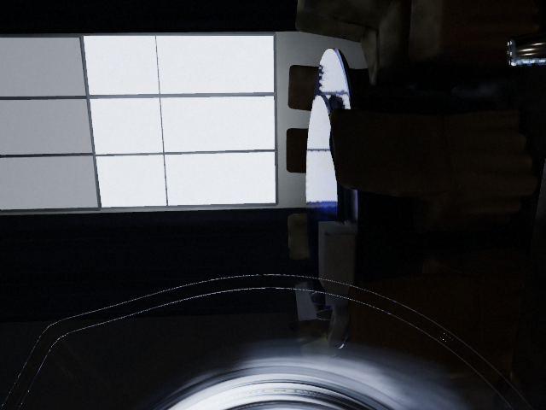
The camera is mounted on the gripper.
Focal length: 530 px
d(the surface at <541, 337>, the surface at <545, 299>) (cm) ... 3.5
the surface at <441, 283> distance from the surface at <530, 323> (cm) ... 156.2
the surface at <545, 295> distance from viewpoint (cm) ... 44.1
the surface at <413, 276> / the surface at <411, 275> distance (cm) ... 0.7
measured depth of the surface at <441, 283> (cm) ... 196.6
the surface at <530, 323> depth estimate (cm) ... 46.6
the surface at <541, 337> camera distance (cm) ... 44.9
